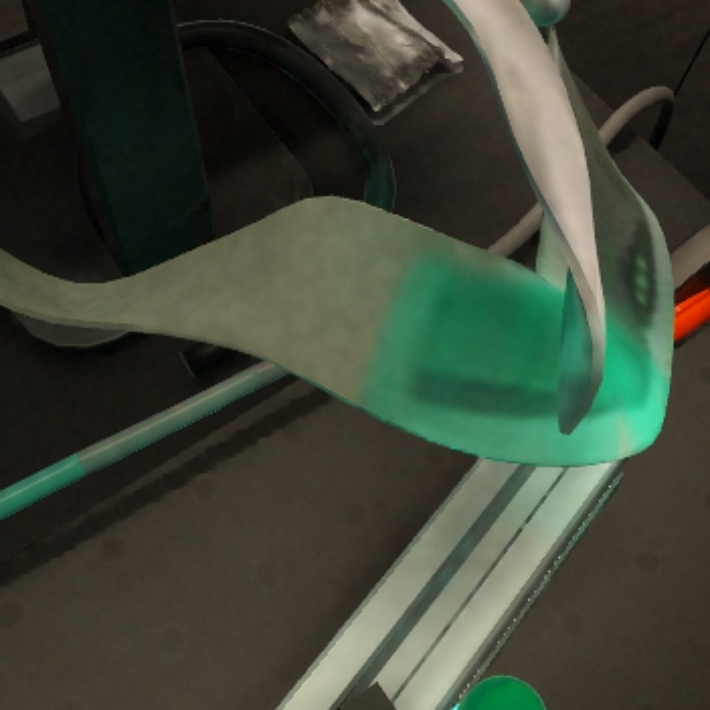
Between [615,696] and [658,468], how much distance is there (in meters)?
0.058

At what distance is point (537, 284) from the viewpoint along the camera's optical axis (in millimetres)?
138

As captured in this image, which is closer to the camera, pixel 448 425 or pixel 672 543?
pixel 448 425

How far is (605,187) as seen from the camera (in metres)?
0.183

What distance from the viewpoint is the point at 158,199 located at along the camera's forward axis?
0.834ft

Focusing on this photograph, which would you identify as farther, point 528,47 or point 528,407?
point 528,407

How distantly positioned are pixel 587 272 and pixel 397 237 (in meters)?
0.030

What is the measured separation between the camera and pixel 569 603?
23.8 centimetres

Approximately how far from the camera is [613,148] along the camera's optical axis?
322mm

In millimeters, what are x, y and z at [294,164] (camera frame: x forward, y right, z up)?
(297, -18, 57)

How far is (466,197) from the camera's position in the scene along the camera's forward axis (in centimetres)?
30.6

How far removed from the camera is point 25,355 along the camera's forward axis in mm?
266

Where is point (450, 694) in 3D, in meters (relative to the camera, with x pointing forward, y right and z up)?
(0.200, 0.019, -0.066)

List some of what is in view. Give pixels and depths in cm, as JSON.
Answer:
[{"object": "vr headset", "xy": [551, 379], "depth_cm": 13.7}]

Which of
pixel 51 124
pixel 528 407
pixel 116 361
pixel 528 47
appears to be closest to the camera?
pixel 528 47

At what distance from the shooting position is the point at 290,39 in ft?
1.079

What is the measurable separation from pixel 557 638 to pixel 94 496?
11.6 centimetres
